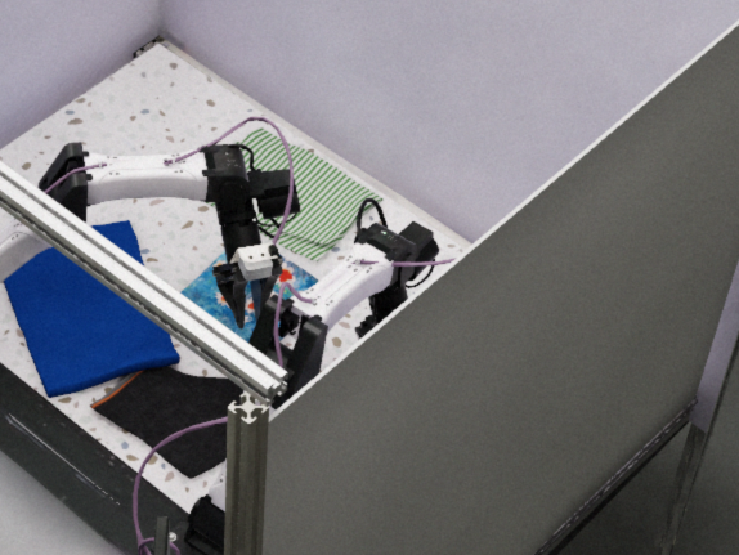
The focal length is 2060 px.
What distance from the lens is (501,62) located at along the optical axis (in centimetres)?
318.0

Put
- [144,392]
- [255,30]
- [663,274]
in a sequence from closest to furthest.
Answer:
1. [663,274]
2. [144,392]
3. [255,30]

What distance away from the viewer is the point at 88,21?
11.773 feet

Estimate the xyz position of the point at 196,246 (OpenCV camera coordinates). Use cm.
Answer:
(-28.9, -5.2, 342.6)

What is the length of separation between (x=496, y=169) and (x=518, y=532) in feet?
2.154

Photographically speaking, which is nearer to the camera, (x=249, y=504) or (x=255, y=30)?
(x=249, y=504)

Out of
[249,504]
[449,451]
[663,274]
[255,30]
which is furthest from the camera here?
[255,30]

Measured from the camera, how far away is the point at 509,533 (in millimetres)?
2937

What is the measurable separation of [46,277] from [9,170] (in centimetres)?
121.8

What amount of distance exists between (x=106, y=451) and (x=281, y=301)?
0.528m

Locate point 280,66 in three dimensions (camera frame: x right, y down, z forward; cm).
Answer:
(-15.6, -36.7, 357.9)

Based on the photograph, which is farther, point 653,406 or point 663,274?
point 653,406

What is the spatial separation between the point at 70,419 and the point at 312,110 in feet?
2.471

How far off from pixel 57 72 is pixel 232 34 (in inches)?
12.40

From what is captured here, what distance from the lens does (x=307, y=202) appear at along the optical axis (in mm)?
3497

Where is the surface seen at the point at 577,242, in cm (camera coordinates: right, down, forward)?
(24.8, -4.2, 246.8)

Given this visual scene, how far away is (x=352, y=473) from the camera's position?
7.567ft

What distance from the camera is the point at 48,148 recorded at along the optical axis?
3.551m

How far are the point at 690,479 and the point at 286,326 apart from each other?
105.2 centimetres

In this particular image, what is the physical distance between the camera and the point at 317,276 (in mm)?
3400

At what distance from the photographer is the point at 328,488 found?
2277mm

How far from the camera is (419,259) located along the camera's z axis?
3.005 meters

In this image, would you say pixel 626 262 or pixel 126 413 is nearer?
pixel 626 262
